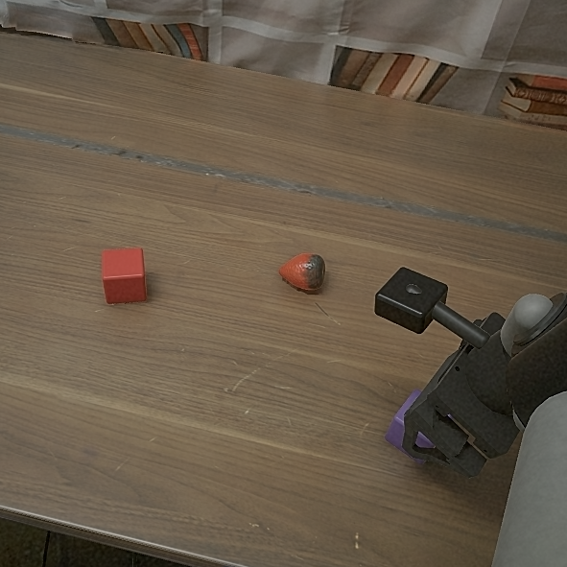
distance camera to the spot at x=358, y=424 = 22.6 in
viewer distance to the spot at x=133, y=209 = 29.0 in
far object the spot at x=182, y=275 vs the spot at x=45, y=449 = The spot at x=182, y=275
the spot at x=322, y=245 depth (from camera) = 28.7 in
lens-to-spot at x=530, y=97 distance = 37.0 in
the spot at x=396, y=178 observed depth = 32.6 in
